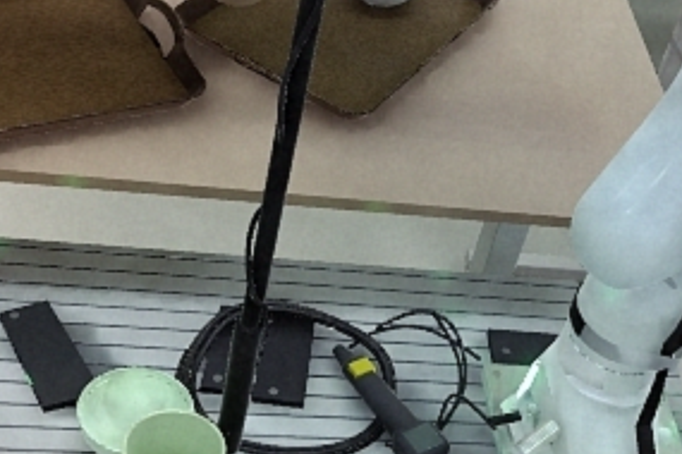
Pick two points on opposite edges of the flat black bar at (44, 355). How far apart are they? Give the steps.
Physical size ≈ 6.1 cm
Edges: (21, 366), (74, 342)
Size in the image = sqrt((74 - 21)^2 + (366 - 342)^2) = 58 px
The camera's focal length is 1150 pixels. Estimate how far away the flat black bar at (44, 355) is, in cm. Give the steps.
Distance from the camera = focal length * physical size / size in the image = 1150 * 6.1 / 58 = 120.9 cm
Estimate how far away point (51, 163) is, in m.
1.22
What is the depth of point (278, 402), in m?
1.26
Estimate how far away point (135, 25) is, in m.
1.41
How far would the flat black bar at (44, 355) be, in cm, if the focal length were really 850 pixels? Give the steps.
Distance from the camera = focal length * physical size / size in the image = 850 * 6.1 / 58 = 89.4 cm
